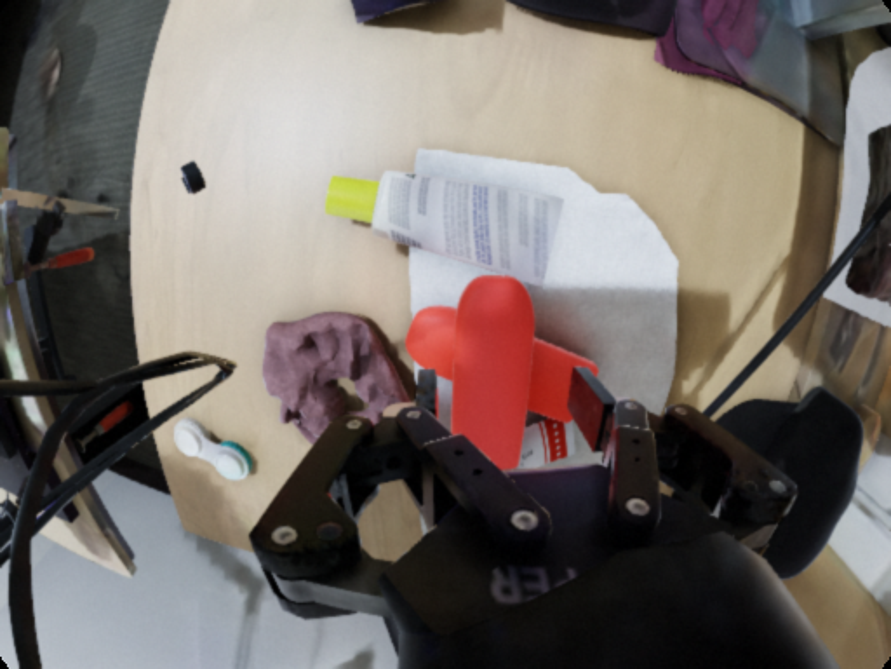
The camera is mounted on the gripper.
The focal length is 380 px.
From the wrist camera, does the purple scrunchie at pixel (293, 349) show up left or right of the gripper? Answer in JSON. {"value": "left"}
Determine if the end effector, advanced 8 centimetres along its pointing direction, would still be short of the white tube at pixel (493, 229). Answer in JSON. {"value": false}
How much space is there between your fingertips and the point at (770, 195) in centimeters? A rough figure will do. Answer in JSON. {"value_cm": 25}
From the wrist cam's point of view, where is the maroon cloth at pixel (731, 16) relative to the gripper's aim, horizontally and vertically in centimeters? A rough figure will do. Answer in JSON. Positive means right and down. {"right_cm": 17, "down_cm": -24}
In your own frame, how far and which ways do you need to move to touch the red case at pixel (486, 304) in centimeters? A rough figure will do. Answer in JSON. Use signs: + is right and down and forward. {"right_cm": -1, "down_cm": -3, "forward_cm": 1}
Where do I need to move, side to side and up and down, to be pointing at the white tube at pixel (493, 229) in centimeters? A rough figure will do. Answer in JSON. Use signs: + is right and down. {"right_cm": 0, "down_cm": -7}
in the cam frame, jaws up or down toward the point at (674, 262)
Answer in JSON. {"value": "up"}
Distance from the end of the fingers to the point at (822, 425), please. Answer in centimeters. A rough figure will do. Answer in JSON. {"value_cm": 31}
